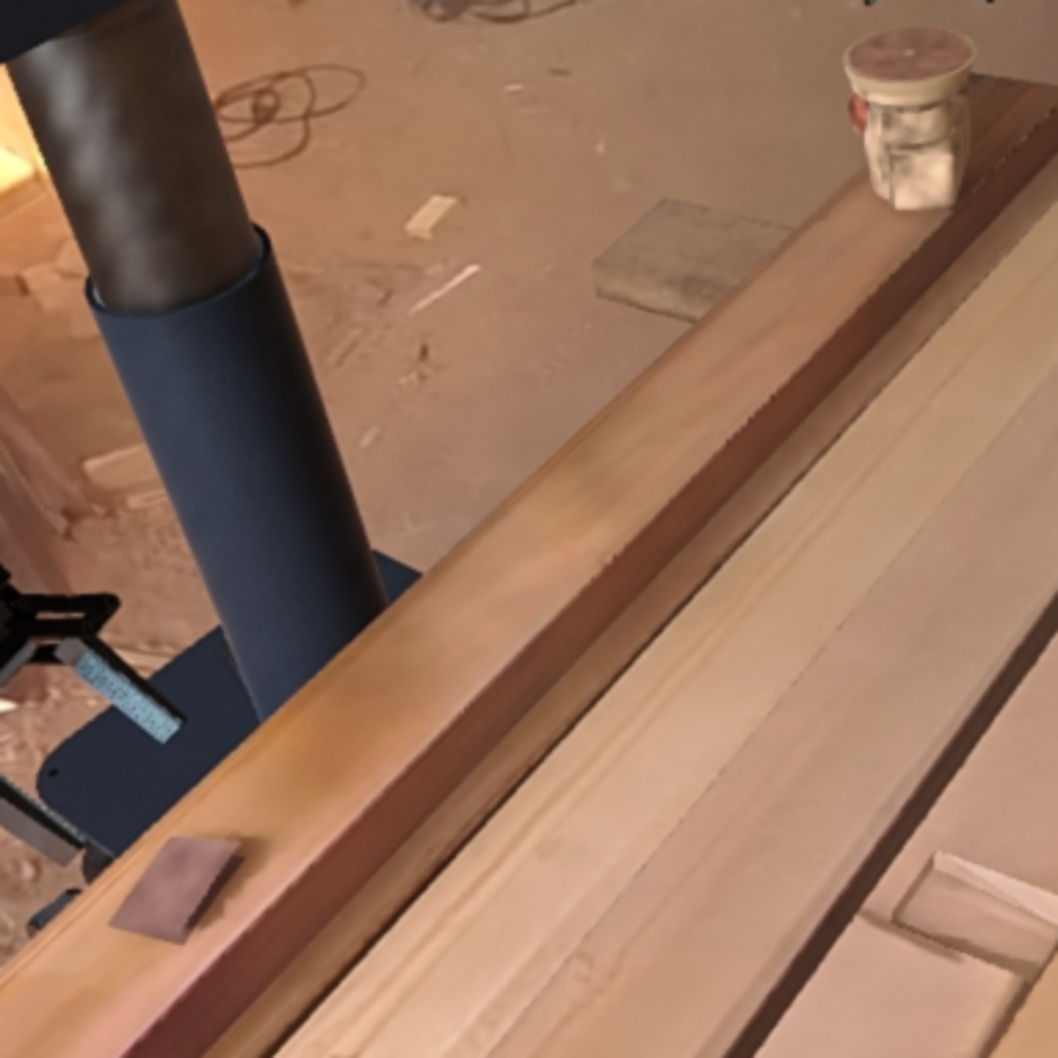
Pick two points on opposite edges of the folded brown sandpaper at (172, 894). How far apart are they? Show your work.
Actual size: about 6.4 cm
Opposite edges: (143, 936), (213, 839)
Size in the image = sqrt((213 - 143)^2 + (936 - 839)^2) = 120 px
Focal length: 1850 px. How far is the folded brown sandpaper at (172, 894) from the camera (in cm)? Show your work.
Depth = focal length * actual size / size in the image = 1850 * 6.4 / 120 = 98.7 cm
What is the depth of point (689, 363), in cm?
131.4
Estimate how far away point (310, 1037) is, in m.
0.96
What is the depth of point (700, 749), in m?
1.08
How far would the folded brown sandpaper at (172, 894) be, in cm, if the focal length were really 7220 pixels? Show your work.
Depth = focal length * actual size / size in the image = 7220 * 6.4 / 120 = 385.1 cm
